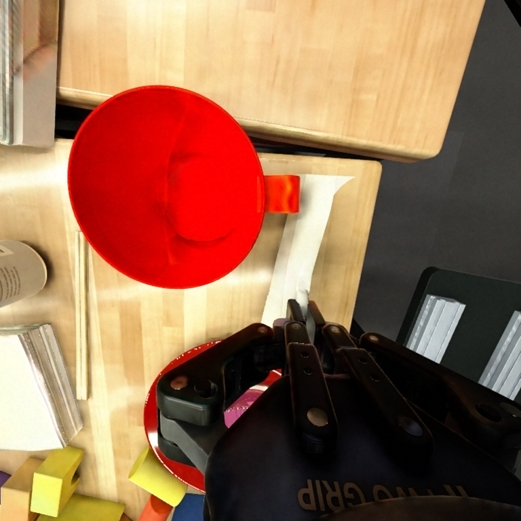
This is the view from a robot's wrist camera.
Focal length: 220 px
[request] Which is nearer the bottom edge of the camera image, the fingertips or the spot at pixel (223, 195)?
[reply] the fingertips
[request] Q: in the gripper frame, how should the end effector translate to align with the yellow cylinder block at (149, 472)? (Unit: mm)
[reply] left: 175 mm and down: 263 mm
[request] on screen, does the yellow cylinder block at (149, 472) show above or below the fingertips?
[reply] below
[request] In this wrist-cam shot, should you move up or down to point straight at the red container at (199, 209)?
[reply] up
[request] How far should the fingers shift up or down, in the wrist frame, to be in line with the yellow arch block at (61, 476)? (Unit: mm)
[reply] down: 266 mm
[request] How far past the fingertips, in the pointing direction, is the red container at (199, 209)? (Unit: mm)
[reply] around 89 mm
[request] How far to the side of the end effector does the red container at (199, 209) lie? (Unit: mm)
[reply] left: 94 mm
